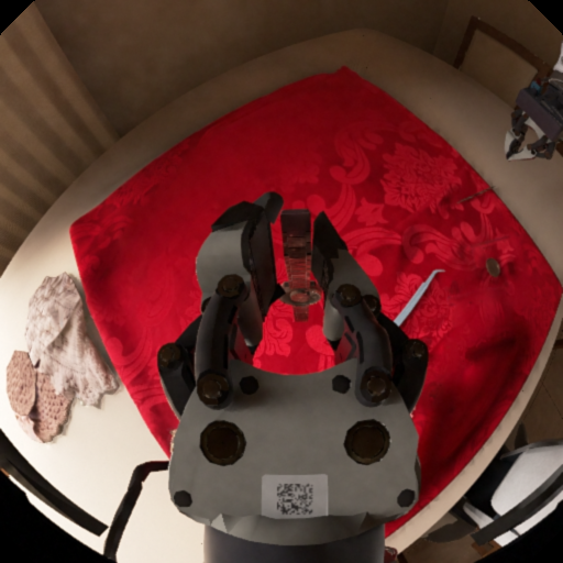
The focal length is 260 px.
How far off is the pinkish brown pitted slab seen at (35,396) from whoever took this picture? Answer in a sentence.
The pinkish brown pitted slab seen at (35,396) sits 29.7 centimeters from the camera.

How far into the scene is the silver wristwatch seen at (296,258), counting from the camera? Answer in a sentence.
Relative to the camera, the silver wristwatch seen at (296,258) sits at a depth of 14.3 centimeters.

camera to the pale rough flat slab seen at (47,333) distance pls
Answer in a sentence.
The depth of the pale rough flat slab seen at (47,333) is 31.4 centimeters.

